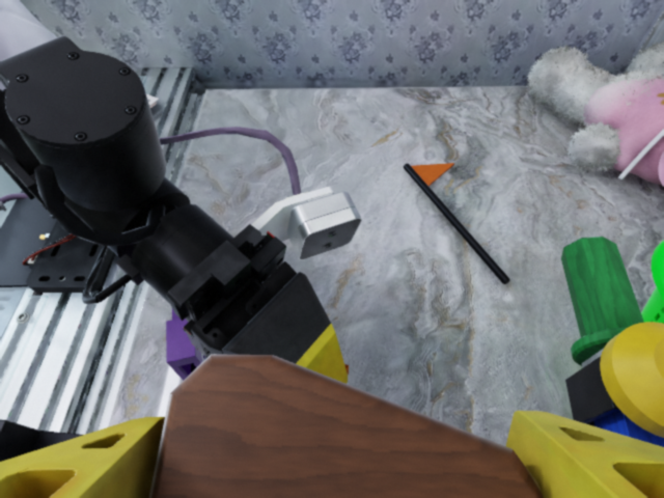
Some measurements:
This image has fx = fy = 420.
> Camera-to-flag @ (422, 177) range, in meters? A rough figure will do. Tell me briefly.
Around 0.51 m.
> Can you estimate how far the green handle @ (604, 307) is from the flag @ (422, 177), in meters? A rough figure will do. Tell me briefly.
Somewhere around 0.36 m.
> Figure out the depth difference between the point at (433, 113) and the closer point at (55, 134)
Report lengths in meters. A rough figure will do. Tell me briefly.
0.41 m.
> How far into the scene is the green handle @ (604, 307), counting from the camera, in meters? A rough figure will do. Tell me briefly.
0.16 m or so.
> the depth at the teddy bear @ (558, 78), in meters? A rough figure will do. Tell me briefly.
About 0.54 m from the camera.
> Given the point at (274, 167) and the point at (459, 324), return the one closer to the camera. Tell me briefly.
The point at (459, 324).
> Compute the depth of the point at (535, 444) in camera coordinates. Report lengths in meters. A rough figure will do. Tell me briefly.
I'd estimate 0.08 m.
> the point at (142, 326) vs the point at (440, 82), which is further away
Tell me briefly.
Probably the point at (440, 82).
